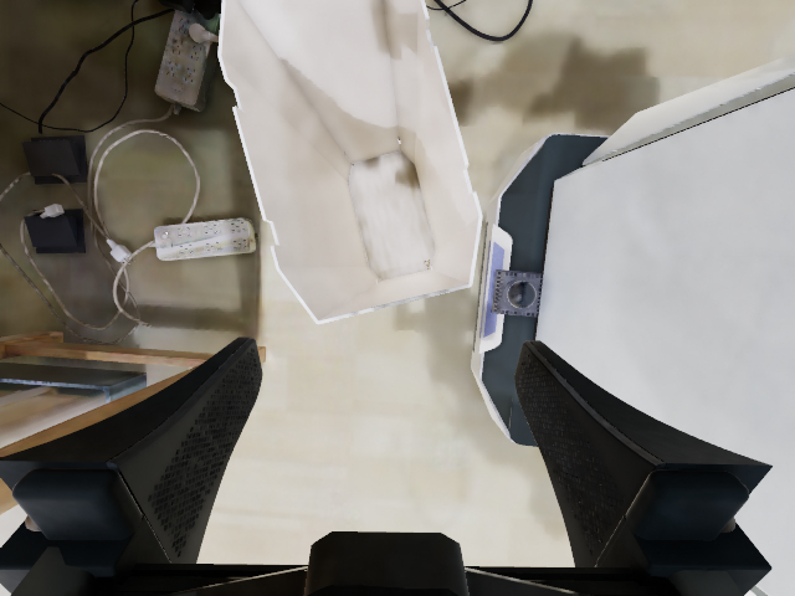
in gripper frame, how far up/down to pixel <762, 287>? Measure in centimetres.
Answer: down 2.2 cm
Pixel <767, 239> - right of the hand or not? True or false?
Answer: true
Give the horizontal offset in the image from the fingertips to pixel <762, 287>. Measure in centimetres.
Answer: right 24.5 cm
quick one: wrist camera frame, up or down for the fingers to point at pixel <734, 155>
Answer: up
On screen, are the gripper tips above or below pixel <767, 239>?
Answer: below
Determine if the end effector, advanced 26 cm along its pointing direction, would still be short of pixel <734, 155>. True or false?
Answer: false
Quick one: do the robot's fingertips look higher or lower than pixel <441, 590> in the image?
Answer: higher
